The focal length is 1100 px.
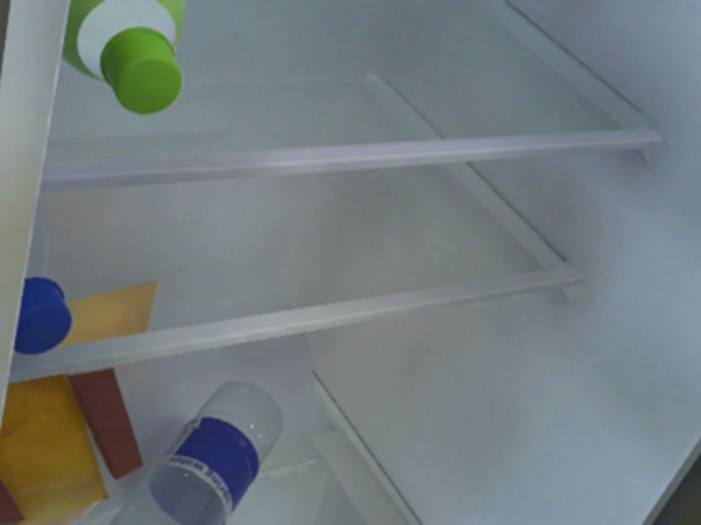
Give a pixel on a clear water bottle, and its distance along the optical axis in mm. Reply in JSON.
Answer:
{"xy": [247, 417], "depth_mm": 890}

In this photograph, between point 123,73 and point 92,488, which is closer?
point 123,73

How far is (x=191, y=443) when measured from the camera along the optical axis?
84.8 cm

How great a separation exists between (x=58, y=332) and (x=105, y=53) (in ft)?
0.438

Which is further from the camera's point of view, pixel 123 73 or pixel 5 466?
pixel 5 466

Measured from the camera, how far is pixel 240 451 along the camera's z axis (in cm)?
86.1

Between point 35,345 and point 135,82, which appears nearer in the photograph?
point 135,82

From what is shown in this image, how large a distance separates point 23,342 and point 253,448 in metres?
0.388

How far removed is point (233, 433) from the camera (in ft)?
2.849

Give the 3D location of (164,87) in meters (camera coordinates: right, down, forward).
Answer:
(-0.080, -0.075, 0.477)

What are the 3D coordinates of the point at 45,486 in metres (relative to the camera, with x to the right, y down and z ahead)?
(-0.214, 0.157, 0.776)

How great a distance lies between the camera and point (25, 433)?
0.799m

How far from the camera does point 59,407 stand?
83.5 centimetres

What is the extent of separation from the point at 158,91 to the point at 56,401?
1.402 feet

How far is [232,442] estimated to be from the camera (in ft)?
2.827

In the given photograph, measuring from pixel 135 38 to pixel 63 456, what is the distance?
1.361 feet

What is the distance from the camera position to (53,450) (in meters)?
0.794

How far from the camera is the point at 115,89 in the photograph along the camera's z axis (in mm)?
470
